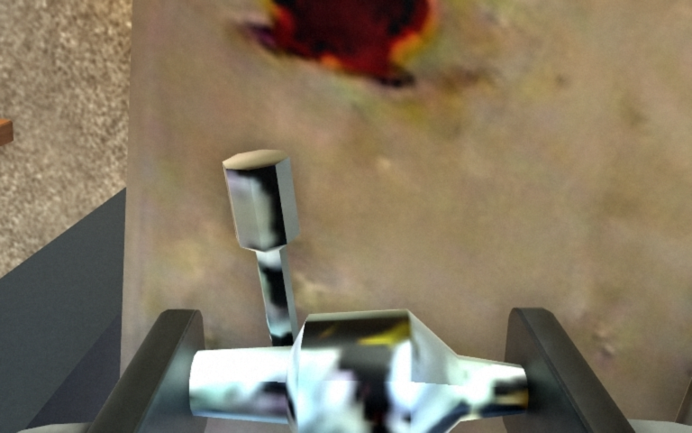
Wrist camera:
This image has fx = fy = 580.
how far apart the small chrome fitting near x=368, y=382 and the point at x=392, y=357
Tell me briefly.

Around 0.5 cm.

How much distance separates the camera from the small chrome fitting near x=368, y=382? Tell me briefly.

Close to 8.0 cm.

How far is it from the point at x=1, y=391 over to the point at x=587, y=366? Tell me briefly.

Around 40.0 cm.

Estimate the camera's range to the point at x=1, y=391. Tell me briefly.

About 37.3 cm.

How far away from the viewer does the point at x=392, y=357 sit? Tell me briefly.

Looks like 8.1 cm.

